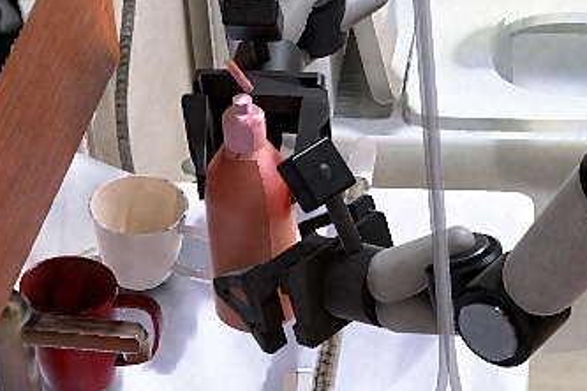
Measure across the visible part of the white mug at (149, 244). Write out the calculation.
Actual size ≈ 10.1 cm
Endpoints: (143, 174), (154, 286)
Apparent size = √((154 - 143)² + (286 - 174)²) = 113 px
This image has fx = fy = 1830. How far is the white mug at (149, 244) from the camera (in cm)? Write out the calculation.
Depth = focal length × actual size / apparent size = 1830 × 10.1 / 113 = 163.6 cm
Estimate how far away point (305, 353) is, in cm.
166.9
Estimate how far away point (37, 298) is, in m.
1.50
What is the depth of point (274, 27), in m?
1.36
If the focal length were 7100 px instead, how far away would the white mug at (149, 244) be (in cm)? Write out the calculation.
Depth = focal length × actual size / apparent size = 7100 × 10.1 / 113 = 634.6 cm
